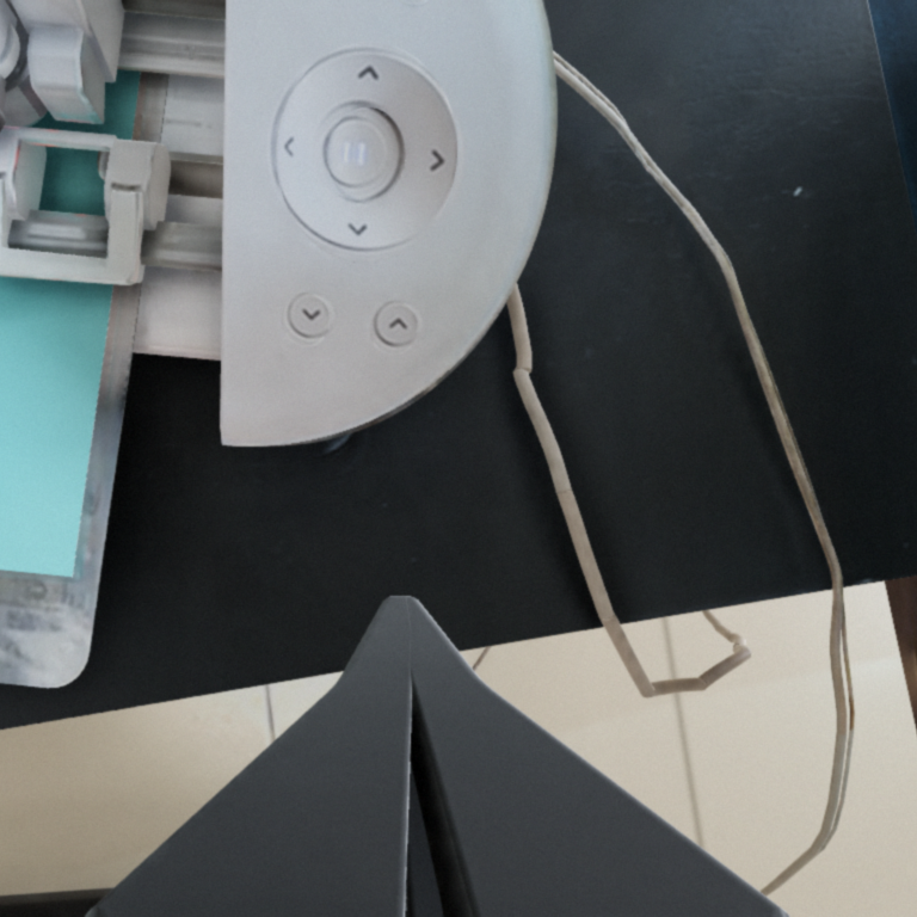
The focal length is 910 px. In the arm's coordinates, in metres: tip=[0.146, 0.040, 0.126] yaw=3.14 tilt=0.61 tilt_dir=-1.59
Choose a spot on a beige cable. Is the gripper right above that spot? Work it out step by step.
Beige cable: pixel (744, 651)
Spot straight below the gripper: (381, 598)
Error right in the image ≈ 0.132 m
Error up in the image ≈ -0.022 m
Image right, in the arm's axes = (cos(yaw), sin(yaw)) = (cos(3.14), sin(3.14)) = (-1.000, 0.002)
Image up, in the arm's axes = (-sin(yaw), cos(yaw)) = (-0.002, -1.000)
Move = error right * image right + error up * image up = 0.132 * (-1.000, 0.002) + (-0.022) * (-0.002, -1.000) = (-0.132, 0.022) m
Goal = tip + move = (0.146, 0.040) + (-0.132, 0.022) = (0.014, 0.062) m
Distance to move = sqrt((-0.132)^2 + 0.022^2) = 0.134 m
Lined up (within 0.02 m)? 0.134 >= 0.02, so no
